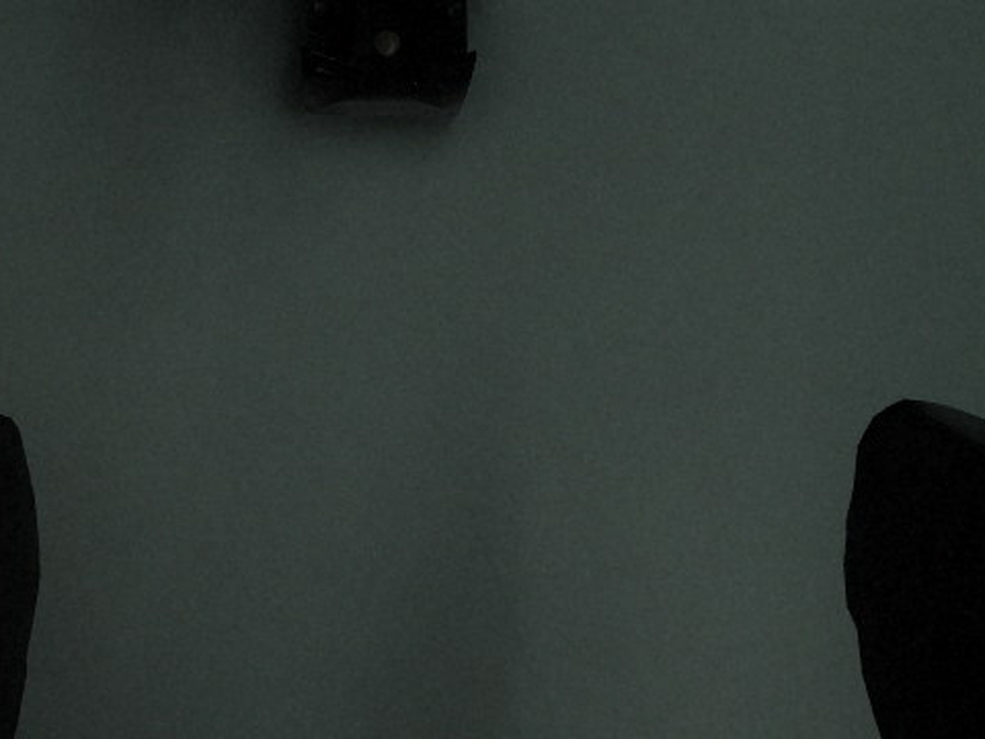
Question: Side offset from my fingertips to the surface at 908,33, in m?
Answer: right by 0.077 metres

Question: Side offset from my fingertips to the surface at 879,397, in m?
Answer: right by 0.067 metres

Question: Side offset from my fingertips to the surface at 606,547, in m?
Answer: right by 0.029 metres

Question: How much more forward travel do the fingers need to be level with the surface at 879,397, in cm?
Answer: 6.3 centimetres

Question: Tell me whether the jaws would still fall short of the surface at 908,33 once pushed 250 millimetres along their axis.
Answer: no

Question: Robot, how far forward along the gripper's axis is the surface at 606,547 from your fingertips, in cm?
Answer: 4.9 centimetres

